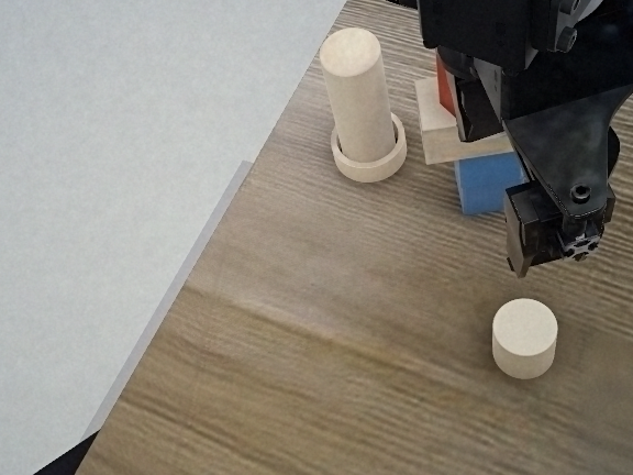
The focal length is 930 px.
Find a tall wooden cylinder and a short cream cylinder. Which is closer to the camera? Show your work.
Tall wooden cylinder: at (370, 142), depth ≈ 48.6 cm
Short cream cylinder: at (515, 348), depth ≈ 41.9 cm
Comparison: 41.9 < 48.6
Answer: short cream cylinder
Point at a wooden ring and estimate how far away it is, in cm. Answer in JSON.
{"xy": [363, 168], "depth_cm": 50.1}
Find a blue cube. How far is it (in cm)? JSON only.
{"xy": [506, 164], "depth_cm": 44.8}
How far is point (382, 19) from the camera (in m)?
0.57
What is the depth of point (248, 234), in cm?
51.4
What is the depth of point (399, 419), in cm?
44.5
